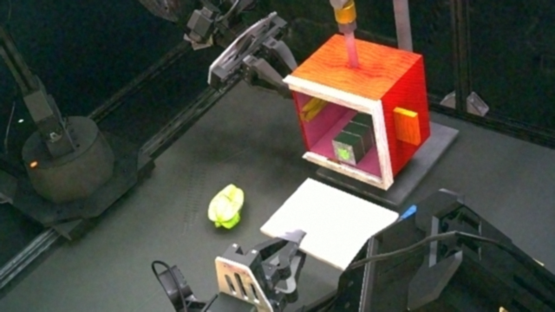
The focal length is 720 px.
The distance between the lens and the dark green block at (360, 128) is 1019 mm.
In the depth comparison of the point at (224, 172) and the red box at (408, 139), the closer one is the red box at (408, 139).
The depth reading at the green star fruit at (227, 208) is 1060 mm.
